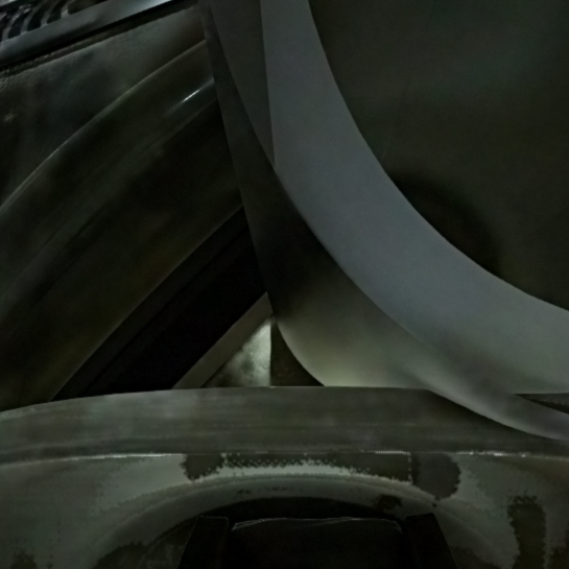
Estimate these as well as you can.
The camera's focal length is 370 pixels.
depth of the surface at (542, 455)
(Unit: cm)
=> 2.1cm
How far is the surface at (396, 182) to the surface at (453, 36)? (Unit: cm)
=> 5.2cm
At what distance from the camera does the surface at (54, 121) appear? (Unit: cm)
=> 7.4cm
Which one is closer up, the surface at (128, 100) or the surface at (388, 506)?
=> the surface at (128, 100)
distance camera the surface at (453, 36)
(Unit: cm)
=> 5.6cm
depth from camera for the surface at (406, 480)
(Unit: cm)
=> 5.4cm
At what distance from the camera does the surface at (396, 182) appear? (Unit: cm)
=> 10.5cm
